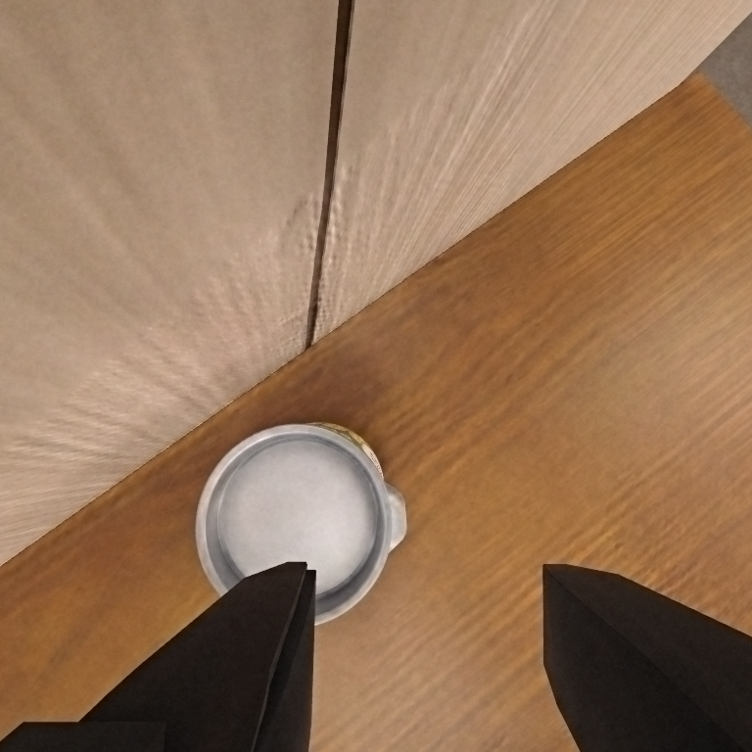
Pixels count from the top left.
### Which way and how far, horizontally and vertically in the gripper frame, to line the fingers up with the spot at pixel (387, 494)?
left: 0.006 m and up: 0.011 m

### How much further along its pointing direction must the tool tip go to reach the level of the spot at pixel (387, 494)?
0.057 m

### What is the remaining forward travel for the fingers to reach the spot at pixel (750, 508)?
0.115 m

